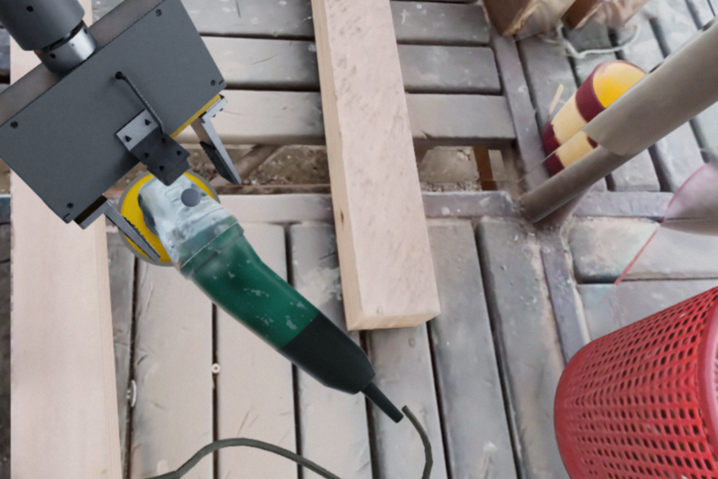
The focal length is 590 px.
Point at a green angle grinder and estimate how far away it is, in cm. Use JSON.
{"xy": [294, 331], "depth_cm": 52.9}
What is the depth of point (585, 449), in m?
0.529
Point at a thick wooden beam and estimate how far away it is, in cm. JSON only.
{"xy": [365, 189], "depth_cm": 57.0}
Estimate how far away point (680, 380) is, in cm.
41.5
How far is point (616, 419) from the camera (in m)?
0.483
